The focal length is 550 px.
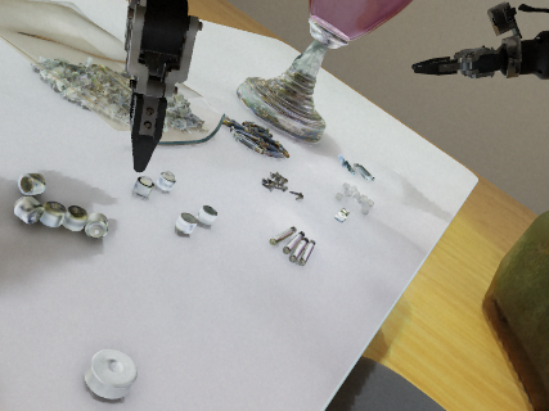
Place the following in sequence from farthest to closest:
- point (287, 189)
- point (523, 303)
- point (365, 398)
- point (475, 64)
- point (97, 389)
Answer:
point (523, 303)
point (475, 64)
point (365, 398)
point (287, 189)
point (97, 389)

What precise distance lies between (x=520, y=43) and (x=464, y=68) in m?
0.09

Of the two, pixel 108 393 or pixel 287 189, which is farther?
pixel 287 189

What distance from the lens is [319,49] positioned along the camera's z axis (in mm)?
830

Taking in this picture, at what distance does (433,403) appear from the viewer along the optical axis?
2.711 ft

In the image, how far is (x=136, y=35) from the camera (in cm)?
31.7

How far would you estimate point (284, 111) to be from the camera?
2.671ft

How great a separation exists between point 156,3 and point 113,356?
19.5 cm

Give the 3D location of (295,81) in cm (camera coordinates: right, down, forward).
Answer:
(3.2, -19.1, 84.2)

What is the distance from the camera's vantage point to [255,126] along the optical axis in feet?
2.38

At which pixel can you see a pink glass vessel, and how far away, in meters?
[283, 91], 0.837 meters

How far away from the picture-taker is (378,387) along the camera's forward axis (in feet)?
2.56

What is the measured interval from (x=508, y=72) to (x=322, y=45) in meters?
0.28

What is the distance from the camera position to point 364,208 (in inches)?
27.56

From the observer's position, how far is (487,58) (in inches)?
30.84

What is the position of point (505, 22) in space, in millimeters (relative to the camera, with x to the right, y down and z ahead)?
(334, -265, 792)

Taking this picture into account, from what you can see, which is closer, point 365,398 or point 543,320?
point 365,398

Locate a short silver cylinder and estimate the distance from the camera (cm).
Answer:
(77, 218), 36.0 cm

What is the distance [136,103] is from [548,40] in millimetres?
659
